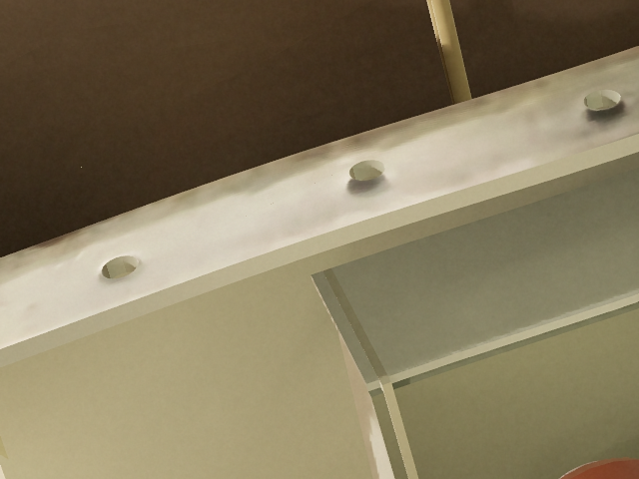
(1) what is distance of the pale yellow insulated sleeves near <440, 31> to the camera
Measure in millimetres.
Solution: 1012 millimeters
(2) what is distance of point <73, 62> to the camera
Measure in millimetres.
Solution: 1004 millimeters
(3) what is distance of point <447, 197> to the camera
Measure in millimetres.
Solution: 712 millimeters
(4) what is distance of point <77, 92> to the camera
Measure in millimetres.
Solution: 1013 millimeters
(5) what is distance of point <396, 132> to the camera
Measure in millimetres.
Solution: 746 millimeters
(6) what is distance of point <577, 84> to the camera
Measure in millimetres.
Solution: 748 millimeters
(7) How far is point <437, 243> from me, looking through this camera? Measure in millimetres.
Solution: 772 millimeters
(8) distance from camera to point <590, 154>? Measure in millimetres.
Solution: 717 millimeters
